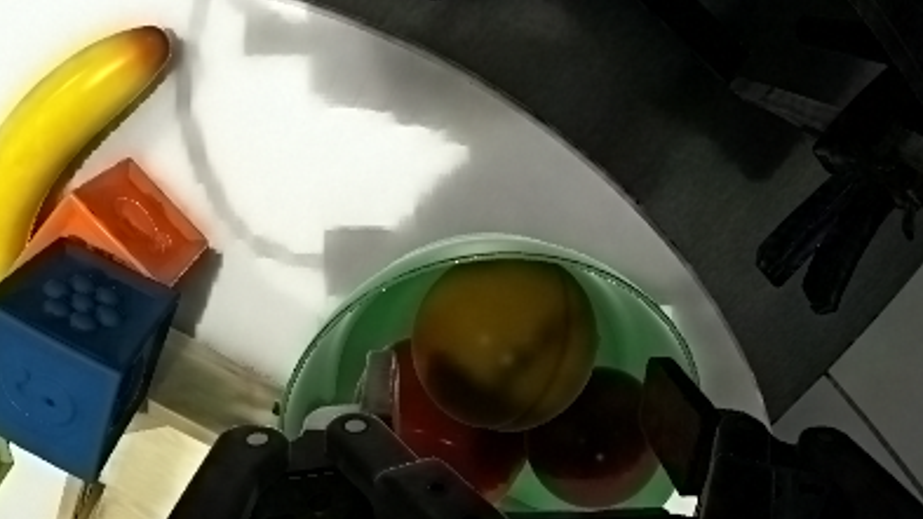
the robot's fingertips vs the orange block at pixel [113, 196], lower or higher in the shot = lower
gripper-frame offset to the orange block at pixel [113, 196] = 15 centimetres to the left, 4 centimetres up and 8 centimetres forward
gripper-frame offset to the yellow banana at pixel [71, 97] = 16 centimetres to the left, 8 centimetres up and 7 centimetres forward
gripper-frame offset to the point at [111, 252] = 14 centimetres to the left, 2 centimetres up and 5 centimetres forward
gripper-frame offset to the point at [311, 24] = 7 centimetres to the left, 10 centimetres up and 9 centimetres forward
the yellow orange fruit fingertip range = 2 centimetres
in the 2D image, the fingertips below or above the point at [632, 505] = above
